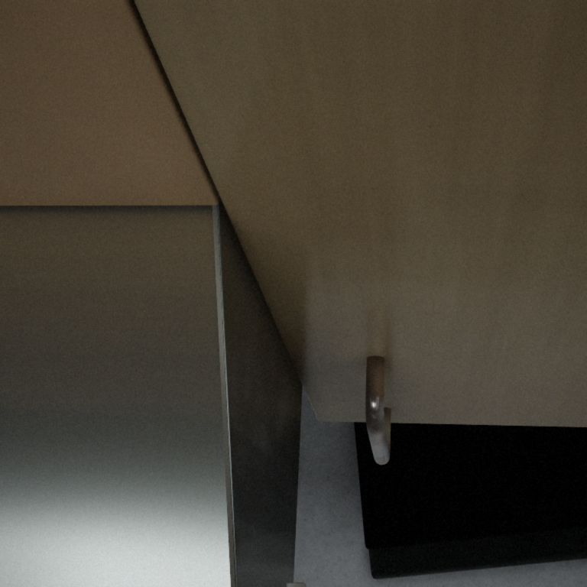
Tell me how far into the scene the spot at pixel (193, 413) sits, measured from the camera.
Approximately 33.9 centimeters.

Depth estimate for the spot at pixel (181, 549), please.
Approximately 35.4 centimeters.

camera to the spot at pixel (87, 571) longer than camera to the spot at pixel (360, 546)?
No.

From where this photo was taken, how far away is the spot at pixel (501, 4)?
Approximately 21.3 centimeters.

distance camera the spot at pixel (446, 471)
Approximately 99.5 centimeters.

Find the depth of the spot at pixel (431, 562).
Approximately 103.4 centimeters.

how far is the spot at pixel (181, 549) from the spot at pixel (501, 4) in real life
Approximately 21.5 centimeters.

